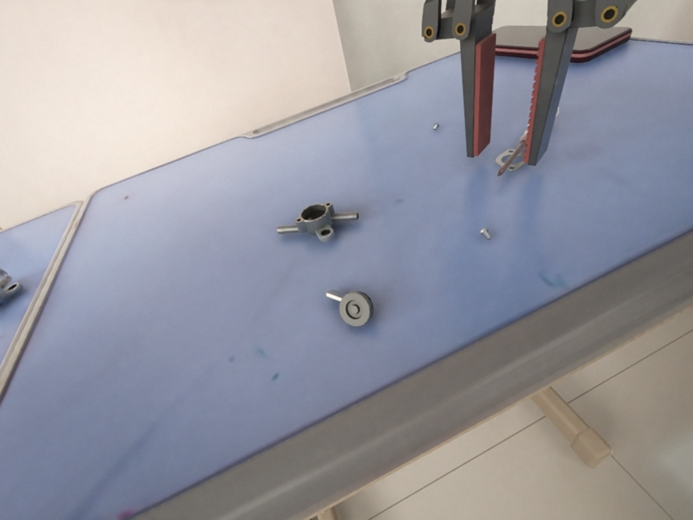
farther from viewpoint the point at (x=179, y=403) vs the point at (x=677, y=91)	the point at (x=677, y=91)
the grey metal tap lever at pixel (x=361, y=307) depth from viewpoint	164 millimetres
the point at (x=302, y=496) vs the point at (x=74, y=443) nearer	the point at (x=302, y=496)
